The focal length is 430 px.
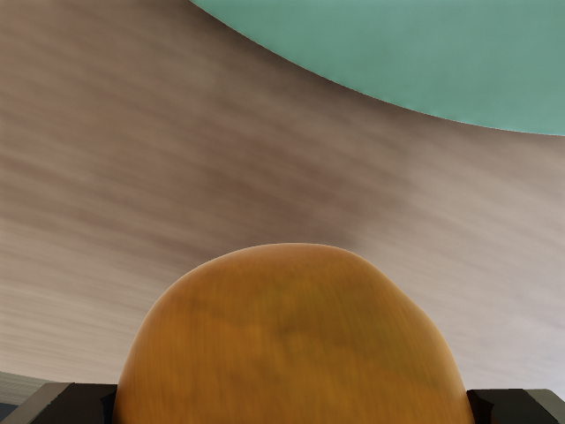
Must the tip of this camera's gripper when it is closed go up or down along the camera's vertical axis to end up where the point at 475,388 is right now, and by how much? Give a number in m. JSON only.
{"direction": "down", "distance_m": 0.043}

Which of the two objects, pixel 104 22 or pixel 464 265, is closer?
pixel 104 22

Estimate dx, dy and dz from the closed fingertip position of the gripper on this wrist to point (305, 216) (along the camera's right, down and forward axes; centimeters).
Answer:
(0.4, -4.0, 3.1)

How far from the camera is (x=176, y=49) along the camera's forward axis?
0.08m

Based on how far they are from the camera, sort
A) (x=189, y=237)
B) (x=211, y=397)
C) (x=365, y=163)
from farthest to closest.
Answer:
(x=189, y=237) → (x=365, y=163) → (x=211, y=397)

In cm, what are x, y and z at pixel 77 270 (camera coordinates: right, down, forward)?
(-6.5, 1.9, 13.7)

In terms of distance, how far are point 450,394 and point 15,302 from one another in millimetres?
145

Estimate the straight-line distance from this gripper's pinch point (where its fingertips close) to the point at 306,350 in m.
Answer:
0.03

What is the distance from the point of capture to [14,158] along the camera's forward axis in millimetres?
103

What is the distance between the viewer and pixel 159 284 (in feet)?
0.47

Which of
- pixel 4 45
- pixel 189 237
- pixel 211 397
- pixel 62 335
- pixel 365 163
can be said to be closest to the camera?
pixel 211 397

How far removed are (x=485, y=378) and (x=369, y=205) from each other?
13.4cm

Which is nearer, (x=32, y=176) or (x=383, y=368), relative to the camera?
(x=383, y=368)

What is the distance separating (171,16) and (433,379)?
7.6cm

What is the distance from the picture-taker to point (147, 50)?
83 mm

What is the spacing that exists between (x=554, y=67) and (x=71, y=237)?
4.81 inches

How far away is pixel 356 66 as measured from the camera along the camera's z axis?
0.07 metres

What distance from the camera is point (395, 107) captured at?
0.09 metres

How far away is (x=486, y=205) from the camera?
4.50 inches

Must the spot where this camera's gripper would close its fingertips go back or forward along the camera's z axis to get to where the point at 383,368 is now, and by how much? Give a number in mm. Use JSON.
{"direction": "back", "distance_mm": 23}

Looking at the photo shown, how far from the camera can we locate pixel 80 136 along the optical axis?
9.8 cm

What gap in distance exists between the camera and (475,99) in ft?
0.24

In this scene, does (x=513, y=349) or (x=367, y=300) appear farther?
(x=513, y=349)

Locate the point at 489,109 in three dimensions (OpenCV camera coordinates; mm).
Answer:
(36, -18, 76)

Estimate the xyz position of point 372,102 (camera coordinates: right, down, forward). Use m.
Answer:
(0.019, -0.023, 0.092)

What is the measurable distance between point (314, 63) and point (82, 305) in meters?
0.13

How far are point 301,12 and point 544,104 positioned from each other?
0.04 m
